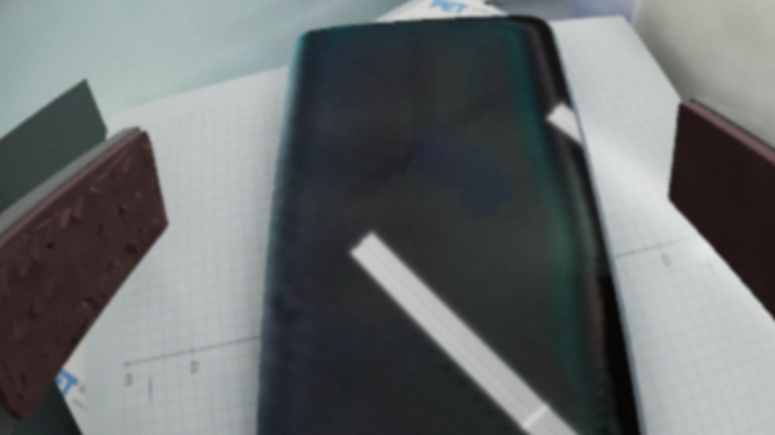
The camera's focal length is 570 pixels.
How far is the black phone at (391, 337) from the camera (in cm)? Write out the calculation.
Physical span ≈ 7.3 cm
Endpoints: (261, 344), (629, 327)
Apparent span = √((629 − 261)² + (344 − 327)²) = 368 px
Depth = focal length × physical span ÷ apparent span = 570 × 7.3 ÷ 368 = 11.3 cm
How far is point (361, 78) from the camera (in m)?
0.145
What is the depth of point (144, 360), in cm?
12.5
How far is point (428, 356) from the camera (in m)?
0.108
